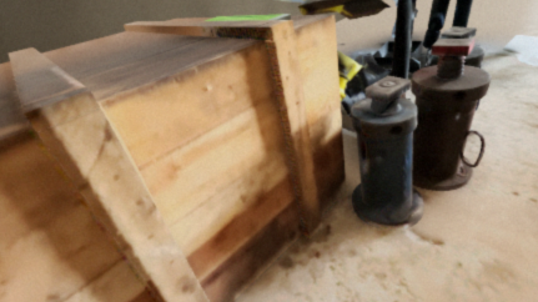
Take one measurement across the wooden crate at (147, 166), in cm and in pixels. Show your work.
True size ≈ 58.5 cm
Edges: (22, 49), (255, 280)
Size in pixels = √((255 - 22)² + (280 - 49)²) = 328 px
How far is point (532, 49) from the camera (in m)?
1.114
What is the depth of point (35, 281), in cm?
25.8
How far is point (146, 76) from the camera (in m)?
0.306
